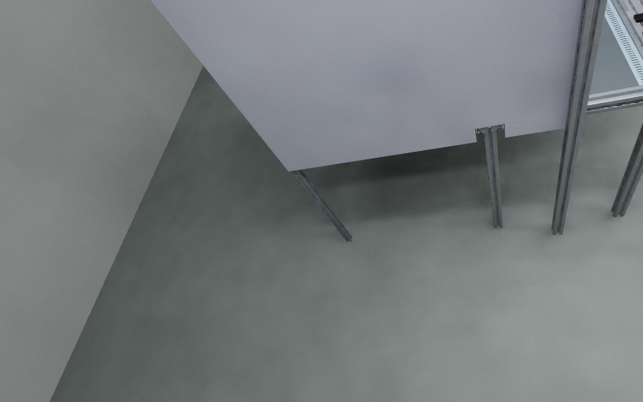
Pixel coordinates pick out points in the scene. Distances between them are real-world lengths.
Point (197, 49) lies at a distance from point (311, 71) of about 34 centimetres.
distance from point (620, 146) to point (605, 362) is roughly 104 centimetres
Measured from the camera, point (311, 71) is 113 centimetres away.
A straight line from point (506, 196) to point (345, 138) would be 101 centimetres long.
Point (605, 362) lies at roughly 137 centimetres from the camera.
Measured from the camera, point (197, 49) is 112 centimetres away.
